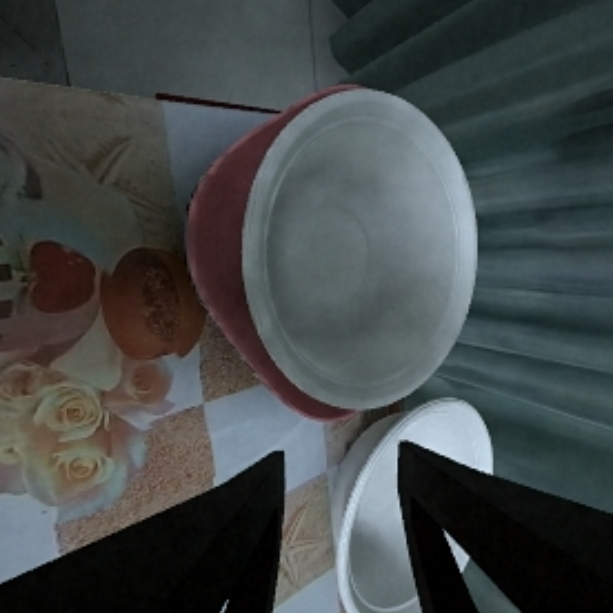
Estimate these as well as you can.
How should the TCP move, along its own three axes, to reach the white bowl located at (320, 287)? Reply in plain English.
=> You'd move 0.2 inches to the left, 1.4 inches up and 4.0 inches forward.
